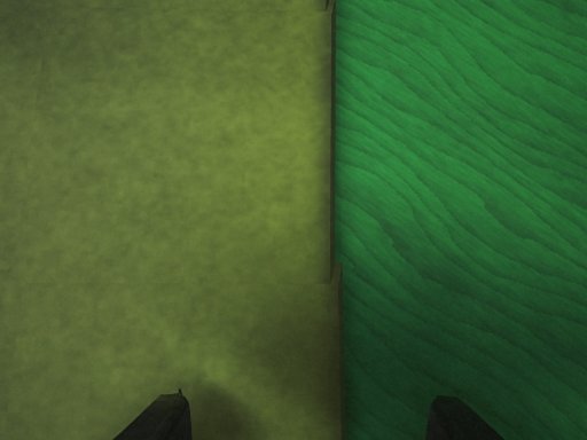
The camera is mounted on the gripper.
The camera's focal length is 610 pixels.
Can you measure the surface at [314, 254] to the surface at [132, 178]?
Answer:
4.8 centimetres
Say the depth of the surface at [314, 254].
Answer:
14.4 centimetres
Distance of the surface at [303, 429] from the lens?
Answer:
13.5 centimetres
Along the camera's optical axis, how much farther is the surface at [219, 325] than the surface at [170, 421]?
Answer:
3.6 centimetres
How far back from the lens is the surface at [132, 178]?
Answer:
14.9 centimetres
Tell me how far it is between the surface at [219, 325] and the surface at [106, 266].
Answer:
3.0 centimetres
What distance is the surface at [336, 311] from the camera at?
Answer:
14.1 centimetres
